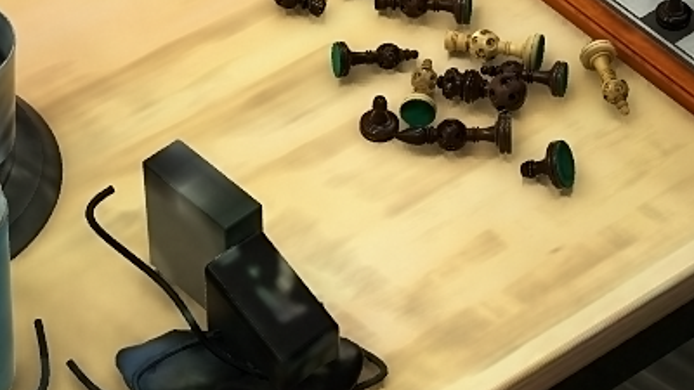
Along the viewing direction, how far away is the point at (242,201)? Give it in centimeters. Return JSON.
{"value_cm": 184}
What is the depth value of the point at (536,30)? Give it in centimeters. Return JSON.
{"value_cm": 214}
distance from the point at (571,35) to the point at (242,201)? Give it in centimeters. Return JSON.
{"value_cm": 41}
Give the depth of the point at (337,101) relative to the camera. Give it in centimeters. Return JSON.
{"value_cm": 208}
